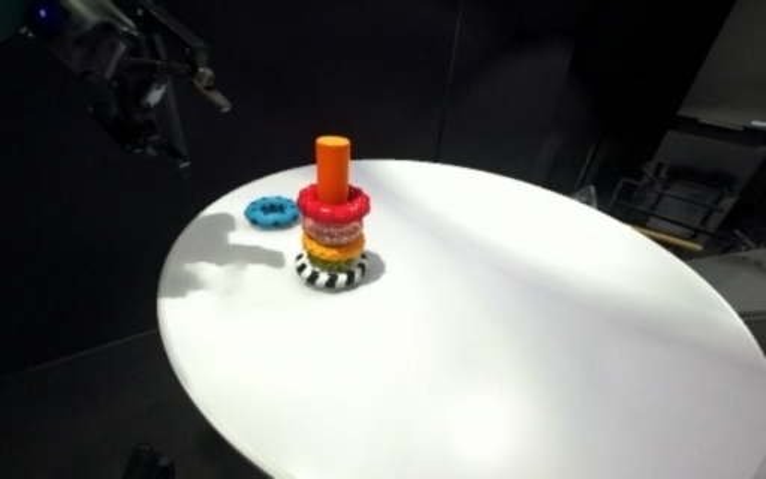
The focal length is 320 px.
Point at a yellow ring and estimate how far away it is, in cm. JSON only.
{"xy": [311, 246], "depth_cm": 41.4}
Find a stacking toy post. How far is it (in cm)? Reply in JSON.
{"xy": [334, 174], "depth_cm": 37.9}
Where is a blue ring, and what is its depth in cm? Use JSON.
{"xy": [256, 214], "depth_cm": 54.7}
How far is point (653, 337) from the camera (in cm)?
41.4
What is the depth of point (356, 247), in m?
0.426
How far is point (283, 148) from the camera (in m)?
1.587
